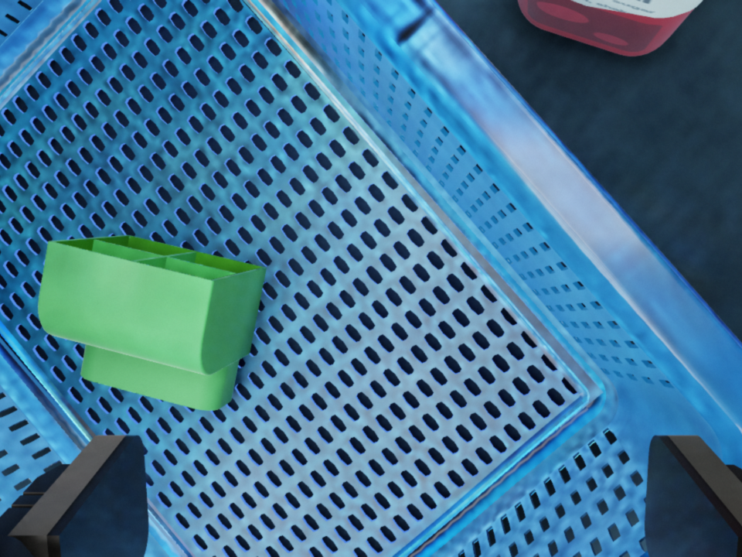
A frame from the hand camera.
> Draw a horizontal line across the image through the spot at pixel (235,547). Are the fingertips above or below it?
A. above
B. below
A. above
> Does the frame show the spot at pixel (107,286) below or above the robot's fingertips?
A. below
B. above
B. above
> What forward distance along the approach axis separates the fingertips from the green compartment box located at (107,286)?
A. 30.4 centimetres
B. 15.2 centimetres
B. 15.2 centimetres
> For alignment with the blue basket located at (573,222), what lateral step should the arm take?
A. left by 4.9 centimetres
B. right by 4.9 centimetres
B. right by 4.9 centimetres
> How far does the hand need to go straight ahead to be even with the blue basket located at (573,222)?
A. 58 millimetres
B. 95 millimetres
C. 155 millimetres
B. 95 millimetres
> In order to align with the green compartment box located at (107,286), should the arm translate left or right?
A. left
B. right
A. left
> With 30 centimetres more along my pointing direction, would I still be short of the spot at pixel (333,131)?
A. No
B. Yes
A. No
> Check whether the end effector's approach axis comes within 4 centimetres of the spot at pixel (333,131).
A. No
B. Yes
A. No
